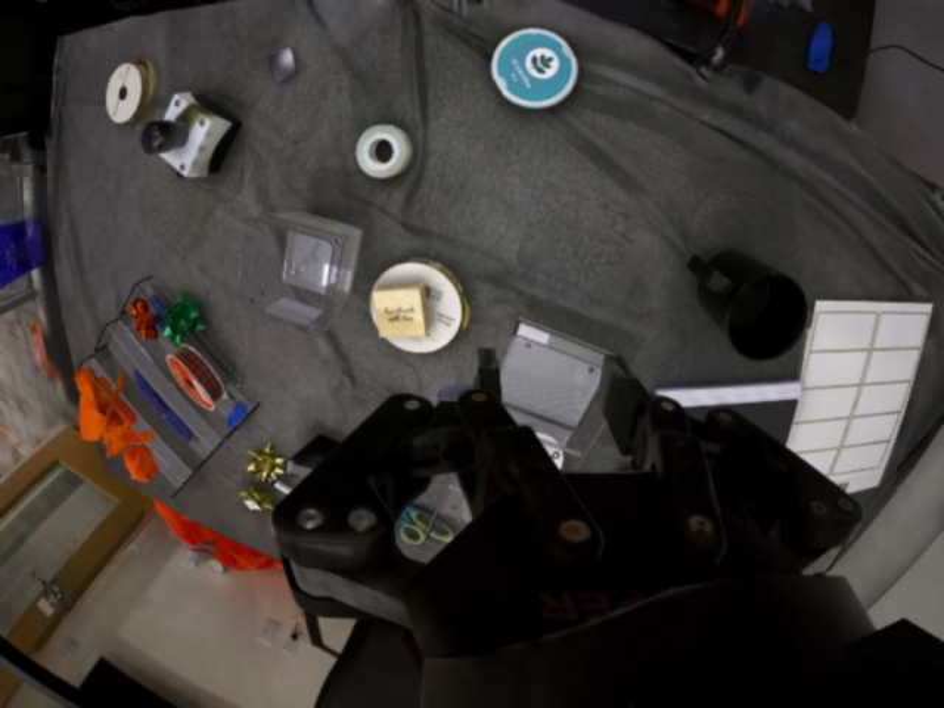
Input: What's the small tan block's width?
Output: 2.1 inches
